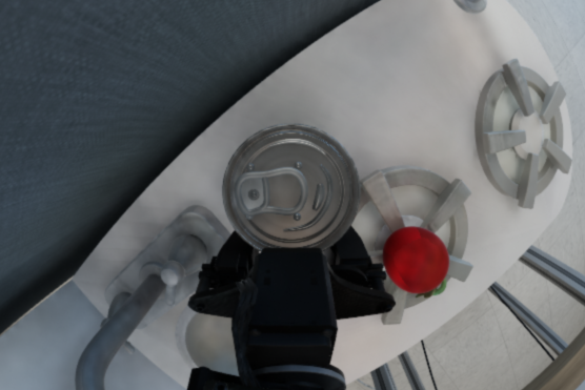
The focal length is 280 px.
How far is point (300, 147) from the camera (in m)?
0.133
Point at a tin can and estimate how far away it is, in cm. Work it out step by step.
Pixel: (286, 182)
Edges: (222, 187), (359, 187)
Size in the image = 359 - 222 = 137 px
Physical size ~ 6.9 cm
Depth = focal length * physical size / size in the image = 280 * 6.9 / 137 = 14.1 cm
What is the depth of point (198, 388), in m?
0.067
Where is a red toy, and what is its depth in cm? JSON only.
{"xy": [418, 270], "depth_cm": 16.5}
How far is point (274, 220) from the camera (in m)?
0.142
